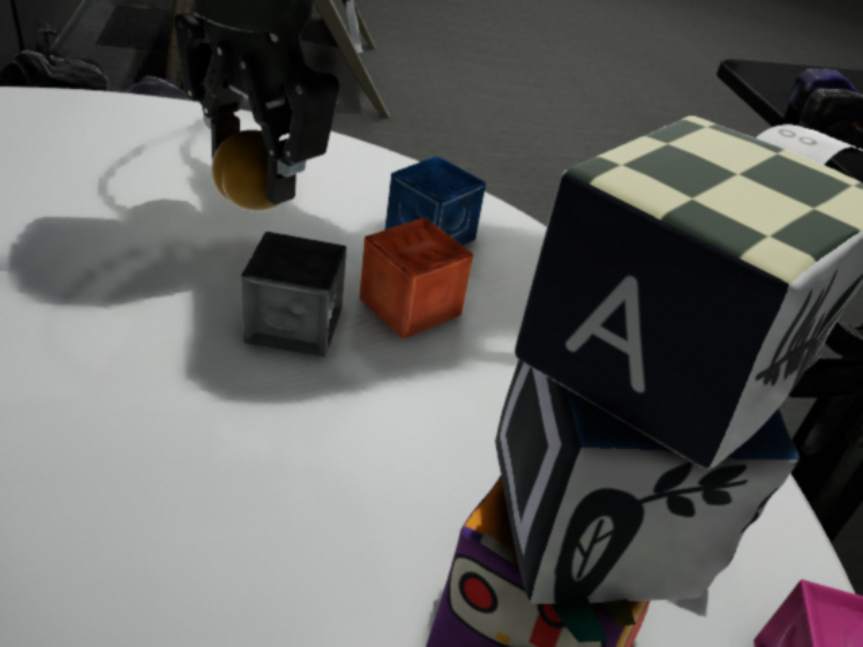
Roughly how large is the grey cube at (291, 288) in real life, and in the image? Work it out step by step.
True size ≈ 7.5 cm
Endpoints: (281, 350), (301, 237)
Size in pixels = √((301 − 281)² + (350 − 237)²) = 115 px
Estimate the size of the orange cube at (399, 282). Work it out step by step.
True size ≈ 8.5 cm
Endpoints: (360, 295), (471, 259)
Size in pixels = √((471 − 360)² + (295 − 259)²) = 117 px
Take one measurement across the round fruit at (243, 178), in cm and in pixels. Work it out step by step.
True size ≈ 5.5 cm
Endpoints: (232, 135), (252, 211)
Size in pixels = √((252 − 232)² + (211 − 135)²) = 79 px
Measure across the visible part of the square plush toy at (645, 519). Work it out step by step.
True size ≈ 8.8 cm
Endpoints: (504, 493), (741, 537)
Size in pixels = √((741 − 504)² + (537 − 493)²) = 241 px
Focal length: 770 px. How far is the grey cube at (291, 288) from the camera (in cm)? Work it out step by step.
Depth = focal length × true size / size in pixels = 770 × 7.5 / 115 = 50.2 cm
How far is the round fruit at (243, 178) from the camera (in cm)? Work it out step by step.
Depth = focal length × true size / size in pixels = 770 × 5.5 / 79 = 53.6 cm
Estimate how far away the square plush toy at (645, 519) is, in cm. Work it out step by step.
Depth = focal length × true size / size in pixels = 770 × 8.8 / 241 = 28.1 cm
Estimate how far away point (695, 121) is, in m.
0.261
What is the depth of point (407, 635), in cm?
35.7
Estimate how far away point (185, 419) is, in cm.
44.2
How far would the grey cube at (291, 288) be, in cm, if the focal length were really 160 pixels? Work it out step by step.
Depth = focal length × true size / size in pixels = 160 × 7.5 / 115 = 10.4 cm
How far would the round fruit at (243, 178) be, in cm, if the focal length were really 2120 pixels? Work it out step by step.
Depth = focal length × true size / size in pixels = 2120 × 5.5 / 79 = 147.6 cm
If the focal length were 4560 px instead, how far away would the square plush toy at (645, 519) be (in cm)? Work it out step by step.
Depth = focal length × true size / size in pixels = 4560 × 8.8 / 241 = 166.5 cm
